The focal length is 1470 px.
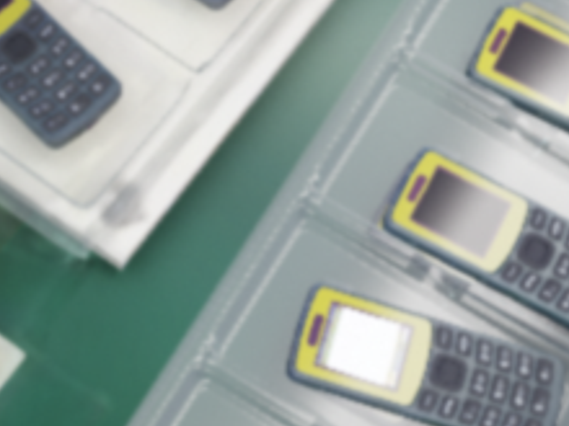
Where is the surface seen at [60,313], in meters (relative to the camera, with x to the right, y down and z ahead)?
(-0.105, 0.047, 0.687)

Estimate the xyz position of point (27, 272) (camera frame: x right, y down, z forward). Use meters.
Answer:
(-0.122, 0.028, 0.693)

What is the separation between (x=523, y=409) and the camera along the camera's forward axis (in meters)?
0.67

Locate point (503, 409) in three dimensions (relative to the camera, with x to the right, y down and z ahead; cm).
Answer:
(9.7, 8.8, 66.7)

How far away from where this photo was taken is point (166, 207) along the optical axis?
702 millimetres

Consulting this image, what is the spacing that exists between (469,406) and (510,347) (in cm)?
3.5

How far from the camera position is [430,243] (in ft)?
2.27

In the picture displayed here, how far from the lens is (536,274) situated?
2.272 ft

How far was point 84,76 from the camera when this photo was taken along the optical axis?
0.70m

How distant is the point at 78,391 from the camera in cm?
67.5

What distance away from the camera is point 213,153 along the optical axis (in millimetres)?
724

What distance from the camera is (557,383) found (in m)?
0.68

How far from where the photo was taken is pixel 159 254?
2.313ft
